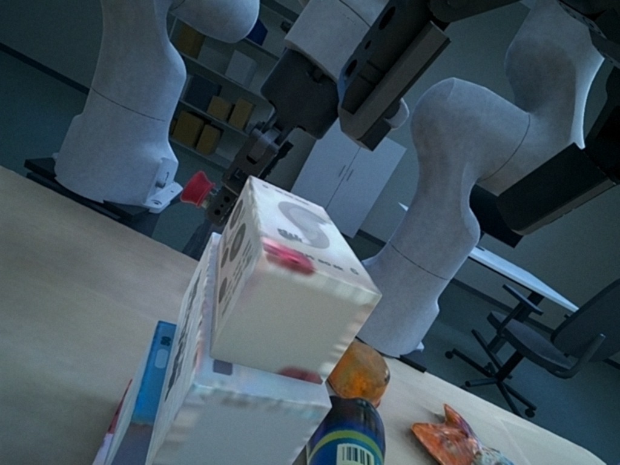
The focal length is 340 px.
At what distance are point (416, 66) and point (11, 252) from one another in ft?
1.353

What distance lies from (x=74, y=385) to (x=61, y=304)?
0.091m

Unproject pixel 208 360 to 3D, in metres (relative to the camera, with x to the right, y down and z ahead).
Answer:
(-0.039, 0.049, 0.128)

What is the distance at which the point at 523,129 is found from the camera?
42.1 cm

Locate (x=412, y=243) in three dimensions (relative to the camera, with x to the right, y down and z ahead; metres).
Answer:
(0.147, 0.015, 0.483)

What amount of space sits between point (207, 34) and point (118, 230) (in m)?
0.322

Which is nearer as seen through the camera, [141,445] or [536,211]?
[536,211]

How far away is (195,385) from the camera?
0.381ft

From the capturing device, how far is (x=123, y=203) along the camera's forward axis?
0.507 meters

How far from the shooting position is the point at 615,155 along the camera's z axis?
4.84 inches

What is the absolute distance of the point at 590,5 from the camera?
83 millimetres

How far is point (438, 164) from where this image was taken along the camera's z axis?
1.476 feet

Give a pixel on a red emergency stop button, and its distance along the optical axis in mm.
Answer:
(204, 191), 338 mm

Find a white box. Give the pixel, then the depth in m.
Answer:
[321,293], 0.126 m

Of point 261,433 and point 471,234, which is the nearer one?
point 261,433

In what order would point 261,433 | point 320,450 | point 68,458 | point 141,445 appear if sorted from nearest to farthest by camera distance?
1. point 261,433
2. point 141,445
3. point 68,458
4. point 320,450

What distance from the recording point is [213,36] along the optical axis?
0.514 metres

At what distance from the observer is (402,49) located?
90 millimetres

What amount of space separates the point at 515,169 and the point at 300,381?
0.422 meters
